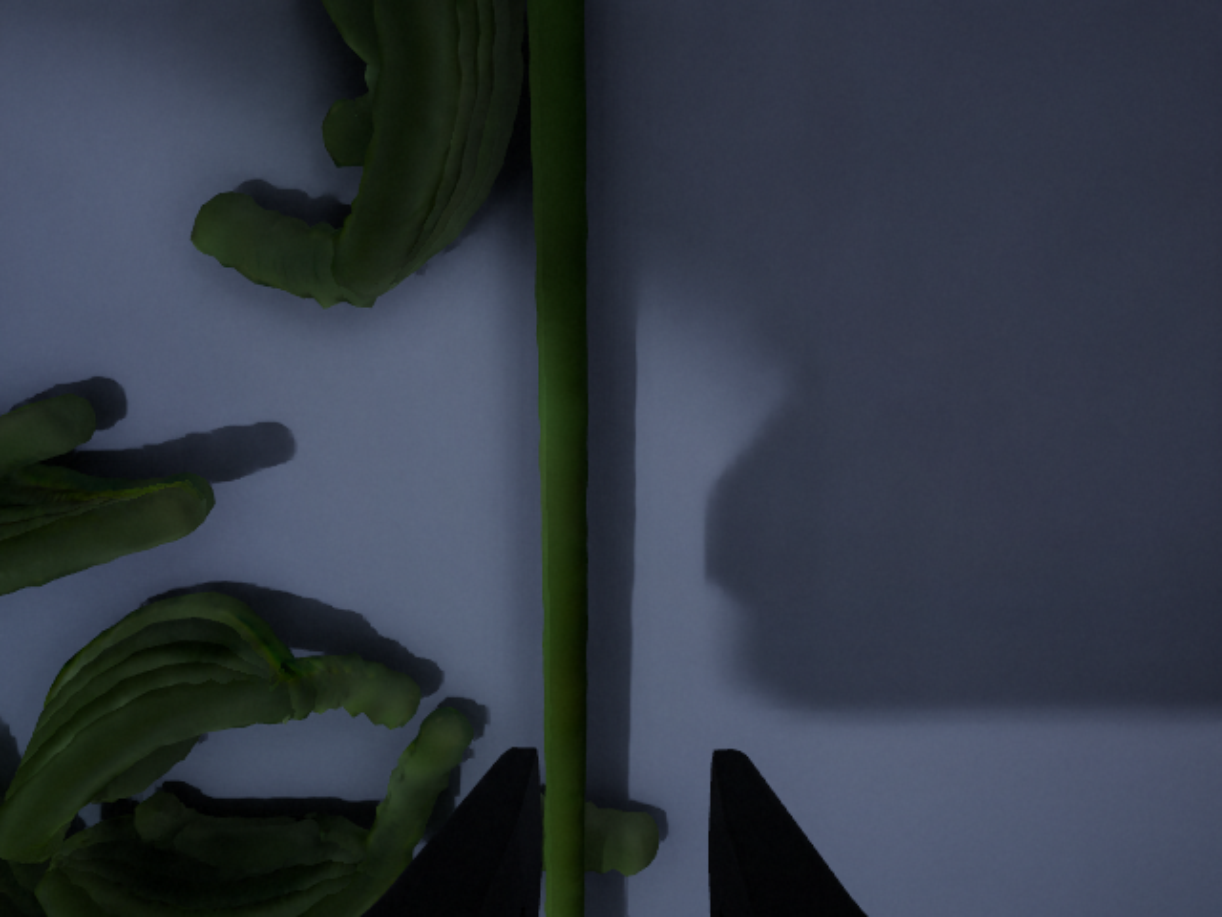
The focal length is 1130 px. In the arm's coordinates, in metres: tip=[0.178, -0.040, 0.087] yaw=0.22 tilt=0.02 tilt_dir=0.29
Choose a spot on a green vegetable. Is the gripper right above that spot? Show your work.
Green vegetable: pixel (275, 837)
Where the gripper would land: (623, 563)
Offset right in the image ≈ -0.050 m
Offset up in the image ≈ -0.042 m
Image right, in the arm's axes = (cos(yaw), sin(yaw)) = (cos(0.22), sin(0.22)) = (0.976, 0.218)
Image up, in the arm's axes = (-sin(yaw), cos(yaw)) = (-0.218, 0.976)
Move = offset right × image right + offset up × image up = -0.050 × (0.976, 0.218) + (-0.042) × (-0.218, 0.976) = (-0.040, -0.052) m
New position = tip + move = (0.178, -0.040) + (-0.040, -0.052) = (0.138, -0.092) m
Distance to move = √((-0.040)² + (-0.052)²) = 0.066 m
Lined up (within 0.02 m)? 0.066 ≥ 0.02, so no
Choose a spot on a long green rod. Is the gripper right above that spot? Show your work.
Long green rod: pixel (560, 209)
Where the gripper would land: (623, 563)
Offset right in the image ≈ -0.006 m
Offset up in the image ≈ 0.052 m
Image right, in the arm's axes = (cos(yaw), sin(yaw)) = (cos(0.22), sin(0.22)) = (0.976, 0.218)
Image up, in the arm's axes = (-sin(yaw), cos(yaw)) = (-0.218, 0.976)
Move = offset right × image right + offset up × image up = -0.006 × (0.976, 0.218) + 0.052 × (-0.218, 0.976) = (-0.017, 0.049) m
New position = tip + move = (0.178, -0.040) + (-0.017, 0.049) = (0.161, 0.009) m
Distance to move = √((-0.017)² + 0.049²) = 0.052 m
Lined up (within 0.02 m)? 0.052 ≥ 0.02, so no
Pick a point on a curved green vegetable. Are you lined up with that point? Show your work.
Curved green vegetable: pixel (443, 96)
Where the gripper would land: (623, 563)
Offset right in the image ≈ -0.016 m
Offset up in the image ≈ 0.064 m
Image right, in the arm's axes = (cos(yaw), sin(yaw)) = (cos(0.22), sin(0.22)) = (0.976, 0.218)
Image up, in the arm's axes = (-sin(yaw), cos(yaw)) = (-0.218, 0.976)
Move = offset right × image right + offset up × image up = -0.016 × (0.976, 0.218) + 0.064 × (-0.218, 0.976) = (-0.030, 0.059) m
New position = tip + move = (0.178, -0.040) + (-0.030, 0.059) = (0.148, 0.019) m
Distance to move = √((-0.030)² + 0.059²) = 0.066 m
Lined up (within 0.02 m)? 0.066 ≥ 0.02, so no
